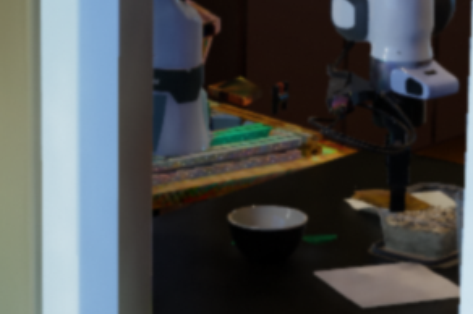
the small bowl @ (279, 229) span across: 0.3 feet.
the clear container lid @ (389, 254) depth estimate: 11.3 feet.
